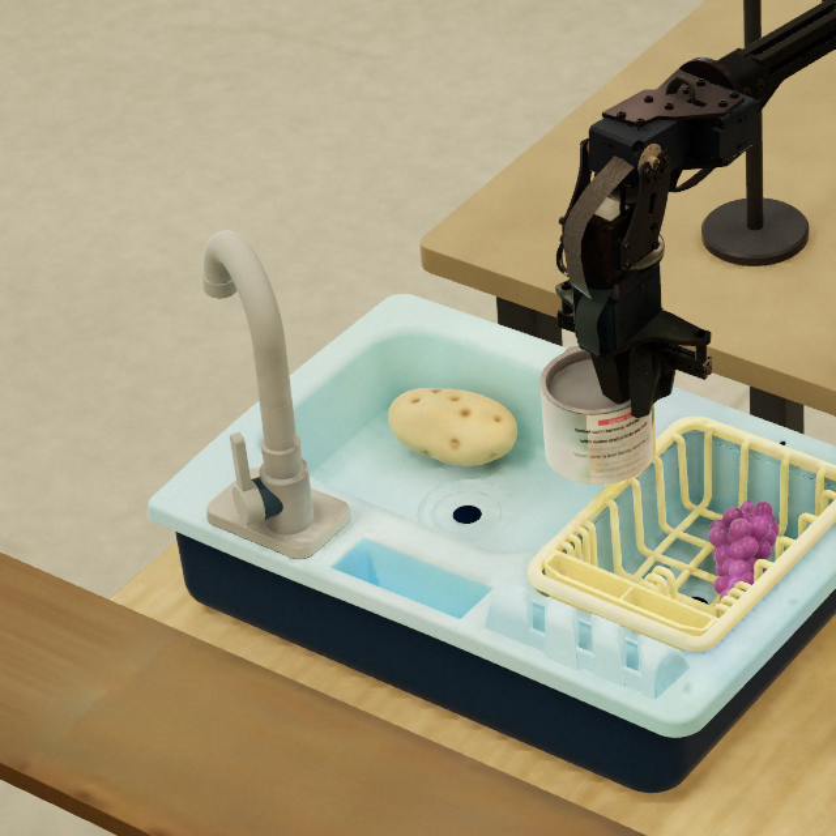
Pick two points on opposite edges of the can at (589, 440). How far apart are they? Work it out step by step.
True span ≈ 6.6 cm
Edges: (543, 435), (655, 448)
Apparent span = √((655 - 543)² + (448 - 435)²) = 113 px
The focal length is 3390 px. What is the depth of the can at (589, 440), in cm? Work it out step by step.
Depth = focal length · true span / apparent span = 3390 · 6.6 / 113 = 198.0 cm
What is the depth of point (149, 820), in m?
1.796
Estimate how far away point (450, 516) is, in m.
2.101
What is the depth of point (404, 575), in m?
1.991
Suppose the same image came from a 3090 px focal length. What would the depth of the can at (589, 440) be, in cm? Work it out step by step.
Depth = focal length · true span / apparent span = 3090 · 6.6 / 113 = 180.5 cm
